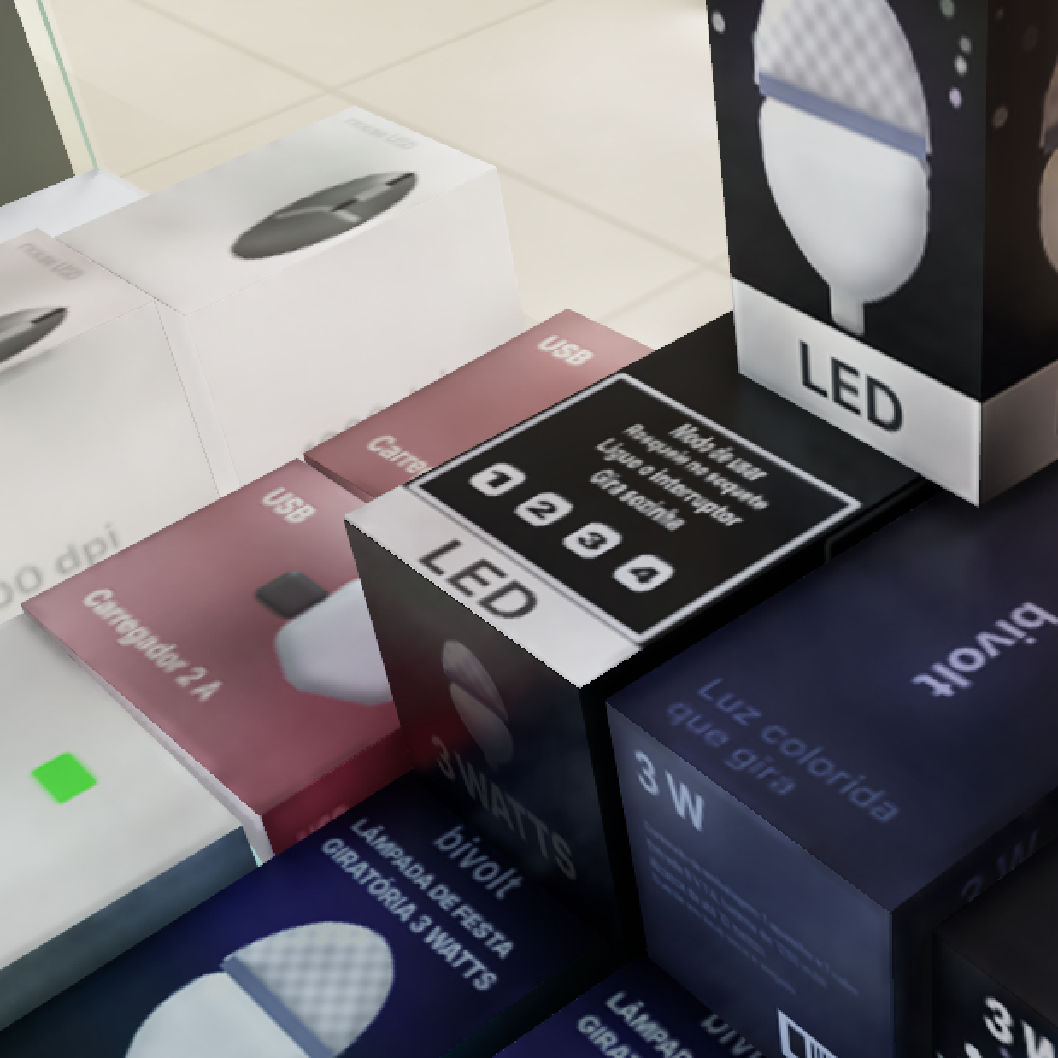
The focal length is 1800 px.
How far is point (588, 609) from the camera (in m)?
0.333
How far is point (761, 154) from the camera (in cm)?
34.4
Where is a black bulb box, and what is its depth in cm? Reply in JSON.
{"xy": [498, 693], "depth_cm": 34.6}
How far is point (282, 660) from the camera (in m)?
0.426
